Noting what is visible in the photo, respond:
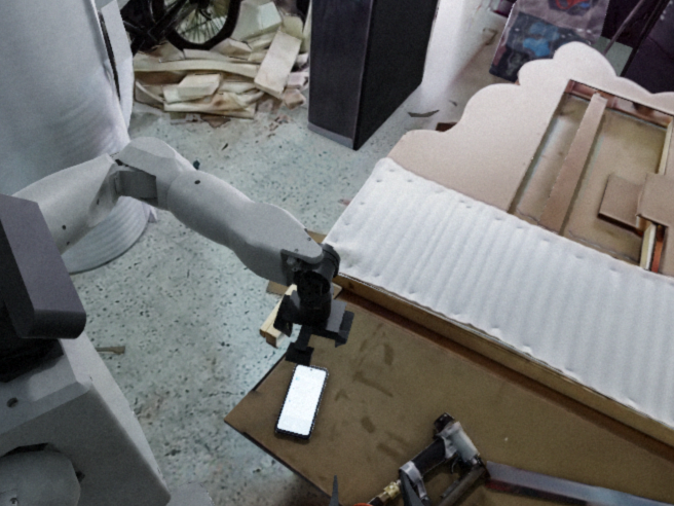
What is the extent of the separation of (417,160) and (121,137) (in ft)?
4.693

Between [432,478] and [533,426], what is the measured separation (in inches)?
10.93

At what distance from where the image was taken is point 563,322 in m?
1.250

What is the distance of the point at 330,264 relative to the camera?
32.00 inches

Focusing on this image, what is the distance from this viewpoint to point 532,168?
5.717ft

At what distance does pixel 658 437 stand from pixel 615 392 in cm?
14.6

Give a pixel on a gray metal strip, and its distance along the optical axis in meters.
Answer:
(560,493), 1.065 meters

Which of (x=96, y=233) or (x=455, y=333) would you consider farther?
(x=96, y=233)

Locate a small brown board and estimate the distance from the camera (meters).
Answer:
(619, 192), 1.670 meters

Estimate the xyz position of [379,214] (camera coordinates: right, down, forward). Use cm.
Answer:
(12.0, -10.7, 144.3)

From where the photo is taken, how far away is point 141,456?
0.671m

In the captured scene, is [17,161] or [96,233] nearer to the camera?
[17,161]

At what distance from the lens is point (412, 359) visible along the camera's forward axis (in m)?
1.253

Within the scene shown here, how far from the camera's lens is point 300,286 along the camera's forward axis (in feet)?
2.661

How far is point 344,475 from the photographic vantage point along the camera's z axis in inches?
42.09

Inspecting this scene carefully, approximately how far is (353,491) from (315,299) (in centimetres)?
48.0

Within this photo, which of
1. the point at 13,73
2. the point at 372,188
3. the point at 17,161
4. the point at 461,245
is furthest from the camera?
the point at 17,161

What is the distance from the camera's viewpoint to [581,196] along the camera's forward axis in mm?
1665

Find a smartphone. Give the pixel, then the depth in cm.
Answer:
(300,397), 116.1 cm

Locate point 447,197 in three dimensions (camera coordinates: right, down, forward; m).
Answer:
(0.325, -0.161, 1.511)
